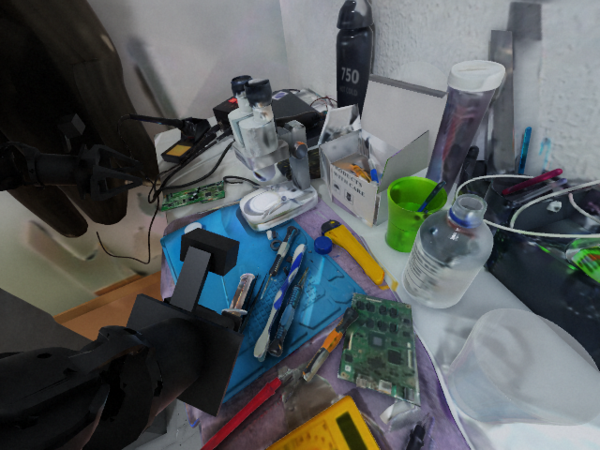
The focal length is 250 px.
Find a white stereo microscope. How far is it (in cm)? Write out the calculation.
Position in the image: (258, 142)
Edge pixels: (256, 78), (282, 221)
Size in pixels = sqrt((282 - 256)**2 + (221 - 78)**2) = 145 px
Physical size ~ 23.2 cm
Distance = focal length * physical size / size in pixels = 250 * 23.2 / 145 = 40.0 cm
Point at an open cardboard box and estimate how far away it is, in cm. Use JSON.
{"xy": [388, 140], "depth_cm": 48.3}
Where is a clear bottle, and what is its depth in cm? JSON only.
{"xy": [468, 246], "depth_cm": 26.1}
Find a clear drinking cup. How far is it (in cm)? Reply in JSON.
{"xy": [531, 377], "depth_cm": 23.9}
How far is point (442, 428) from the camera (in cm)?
25.9
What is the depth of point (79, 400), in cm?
10.4
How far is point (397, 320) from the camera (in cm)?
33.1
